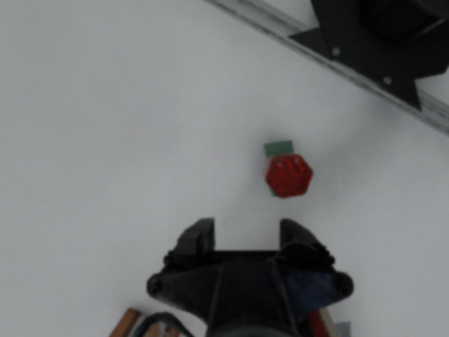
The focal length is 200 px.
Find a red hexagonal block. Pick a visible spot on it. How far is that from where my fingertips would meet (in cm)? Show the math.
Where the fingertips would meet: at (247, 235), depth ≈ 16.5 cm
Red hexagonal block: at (278, 169), depth ≈ 18.5 cm
Ahead = object depth − fingertip depth = 18.5 − 16.5 = 2.0 cm
Right of the fingertips ≈ 2.8 cm
Down from the fingertips ≈ -5.0 cm
Straight-line distance = √(ahead² + right² + down²) = √(2.0² + 2.8² + (-5.0)²) = 6.1 cm
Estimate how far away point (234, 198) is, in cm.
26.0
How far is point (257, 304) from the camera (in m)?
0.07
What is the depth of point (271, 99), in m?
0.25
